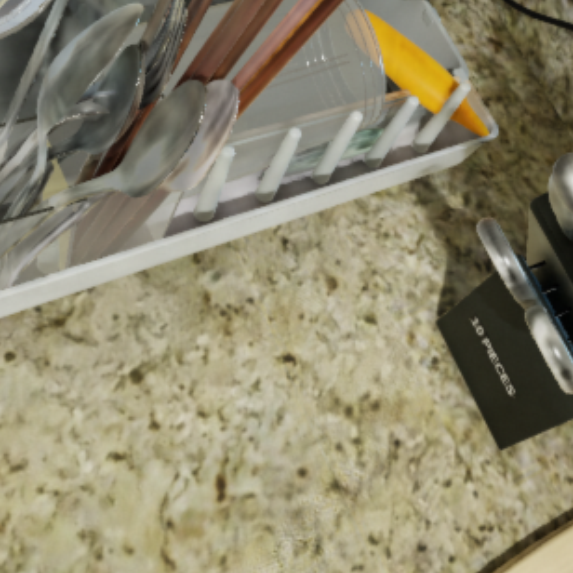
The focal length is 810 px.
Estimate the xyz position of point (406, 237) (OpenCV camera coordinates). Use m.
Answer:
(0.086, -0.035, 0.572)

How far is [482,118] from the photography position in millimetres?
515

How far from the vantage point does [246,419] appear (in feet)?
1.628

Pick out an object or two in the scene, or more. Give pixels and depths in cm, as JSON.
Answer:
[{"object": "spoon", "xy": [121, 69], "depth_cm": 34.7}]

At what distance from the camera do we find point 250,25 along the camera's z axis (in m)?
0.313

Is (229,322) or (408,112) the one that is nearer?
(408,112)

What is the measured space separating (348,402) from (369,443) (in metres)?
0.028

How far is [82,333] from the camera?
491mm

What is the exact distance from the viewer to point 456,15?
2.196ft

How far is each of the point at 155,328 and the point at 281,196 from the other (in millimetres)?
109

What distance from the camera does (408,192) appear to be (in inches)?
23.12

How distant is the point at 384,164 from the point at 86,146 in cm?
22.6

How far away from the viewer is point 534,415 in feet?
1.568

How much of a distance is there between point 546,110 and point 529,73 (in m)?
0.038

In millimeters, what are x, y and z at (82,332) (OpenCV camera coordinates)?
(-115, 25, 492)

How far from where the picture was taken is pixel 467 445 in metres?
0.525
